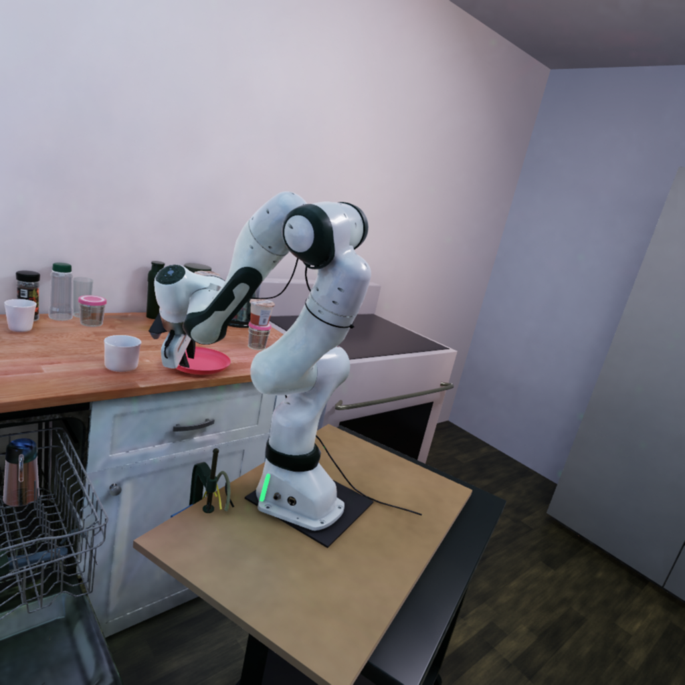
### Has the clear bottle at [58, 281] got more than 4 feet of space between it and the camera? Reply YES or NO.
YES

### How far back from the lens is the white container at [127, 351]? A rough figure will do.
4 feet

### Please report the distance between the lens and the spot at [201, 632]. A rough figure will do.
6 feet

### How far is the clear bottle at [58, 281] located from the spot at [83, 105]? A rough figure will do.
2 feet

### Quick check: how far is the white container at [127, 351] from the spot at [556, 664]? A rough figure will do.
6 feet

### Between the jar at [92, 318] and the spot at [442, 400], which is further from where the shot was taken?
the spot at [442, 400]

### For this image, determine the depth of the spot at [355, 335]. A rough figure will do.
7 feet

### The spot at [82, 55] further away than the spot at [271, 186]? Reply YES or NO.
NO

